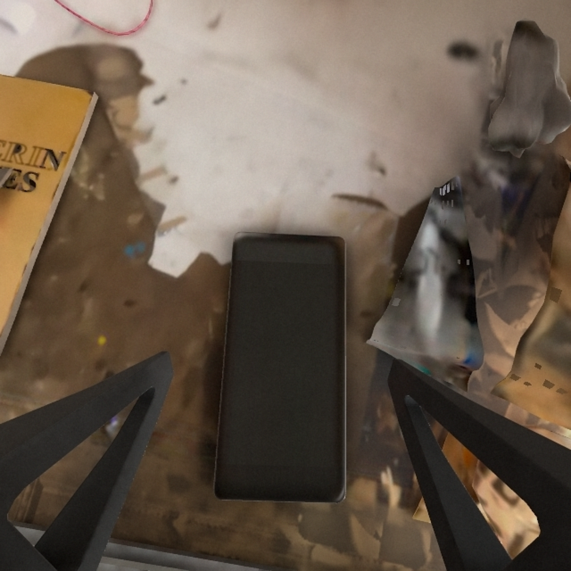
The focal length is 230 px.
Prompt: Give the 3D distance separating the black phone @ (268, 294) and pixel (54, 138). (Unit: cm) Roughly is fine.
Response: Roughly 21 centimetres.

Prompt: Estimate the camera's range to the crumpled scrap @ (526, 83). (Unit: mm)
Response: It's about 164 millimetres away.

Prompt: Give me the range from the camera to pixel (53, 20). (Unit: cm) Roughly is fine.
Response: Pixel (53, 20) sits about 20 centimetres away.

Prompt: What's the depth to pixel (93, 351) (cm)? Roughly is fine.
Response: Depth: 16 centimetres.

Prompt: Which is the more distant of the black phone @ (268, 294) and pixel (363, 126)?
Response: Pixel (363, 126) is the farther one.

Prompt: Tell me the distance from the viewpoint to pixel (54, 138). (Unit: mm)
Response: About 180 millimetres.

